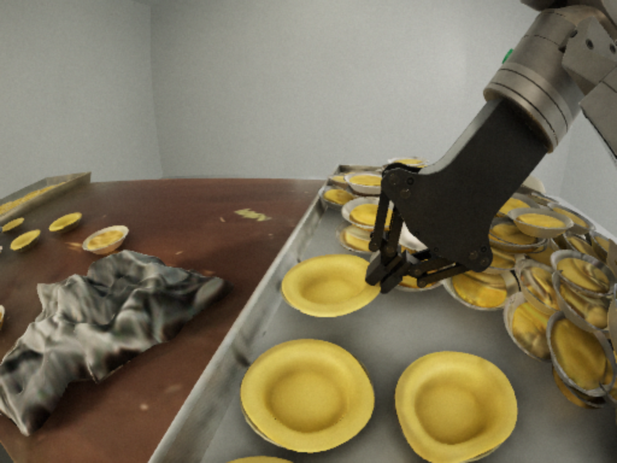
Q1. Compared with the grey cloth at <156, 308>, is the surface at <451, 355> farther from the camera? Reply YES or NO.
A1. NO

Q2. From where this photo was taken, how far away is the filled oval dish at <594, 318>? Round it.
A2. The filled oval dish at <594, 318> sits 12 cm from the camera.

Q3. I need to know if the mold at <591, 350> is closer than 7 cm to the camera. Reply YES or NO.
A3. NO

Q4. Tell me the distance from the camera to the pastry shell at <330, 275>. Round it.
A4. From the viewpoint of this photo, the pastry shell at <330, 275> is 23 cm away.

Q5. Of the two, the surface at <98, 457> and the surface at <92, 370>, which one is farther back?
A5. Of the pair the surface at <98, 457> and the surface at <92, 370>, the one farther out is the surface at <92, 370>.

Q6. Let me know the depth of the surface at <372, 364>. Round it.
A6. Looking through the camera, the surface at <372, 364> is about 17 cm away.

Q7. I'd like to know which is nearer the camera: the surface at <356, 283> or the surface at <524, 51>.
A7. Between the surface at <356, 283> and the surface at <524, 51>, the one closer to the camera is the surface at <524, 51>.

